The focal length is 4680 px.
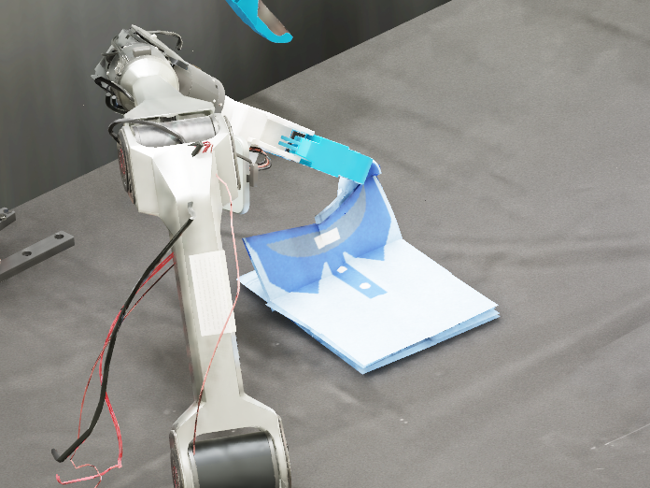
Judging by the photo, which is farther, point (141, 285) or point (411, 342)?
point (411, 342)

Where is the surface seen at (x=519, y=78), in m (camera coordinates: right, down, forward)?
(0.204, -0.174, 4.904)

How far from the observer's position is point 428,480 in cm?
425.7

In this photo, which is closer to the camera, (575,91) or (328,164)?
(328,164)

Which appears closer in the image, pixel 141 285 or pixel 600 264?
pixel 141 285

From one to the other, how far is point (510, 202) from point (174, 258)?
70.1 cm

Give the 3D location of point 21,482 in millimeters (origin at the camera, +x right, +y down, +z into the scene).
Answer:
(-279, 219, 4287)

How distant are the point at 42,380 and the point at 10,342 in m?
0.079

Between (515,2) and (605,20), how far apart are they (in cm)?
10.6

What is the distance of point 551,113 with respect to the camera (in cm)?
483.5

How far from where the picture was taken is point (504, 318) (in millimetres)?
4493

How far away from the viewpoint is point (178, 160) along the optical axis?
4058 mm

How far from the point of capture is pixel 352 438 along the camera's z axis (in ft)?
14.185

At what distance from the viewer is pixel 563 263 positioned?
4.576 metres

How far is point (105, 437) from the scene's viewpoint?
4.345 m

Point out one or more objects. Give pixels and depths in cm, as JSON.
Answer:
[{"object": "polo shirt", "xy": [378, 312], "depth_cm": 447.4}]

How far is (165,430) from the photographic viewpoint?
14.276 feet

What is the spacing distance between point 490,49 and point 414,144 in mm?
216
